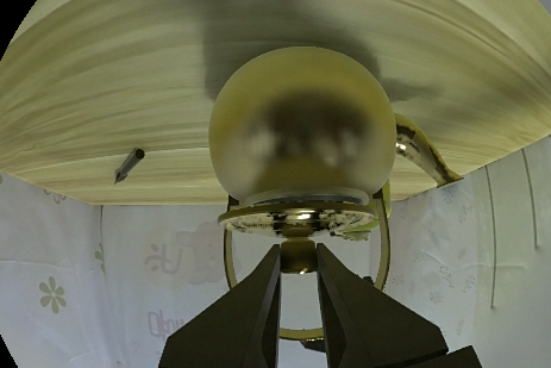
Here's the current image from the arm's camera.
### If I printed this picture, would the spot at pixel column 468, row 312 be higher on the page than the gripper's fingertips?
No.

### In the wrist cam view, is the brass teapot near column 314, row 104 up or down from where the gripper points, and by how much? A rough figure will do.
Up by 0.07 metres.

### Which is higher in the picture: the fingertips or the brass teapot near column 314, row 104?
The brass teapot near column 314, row 104.

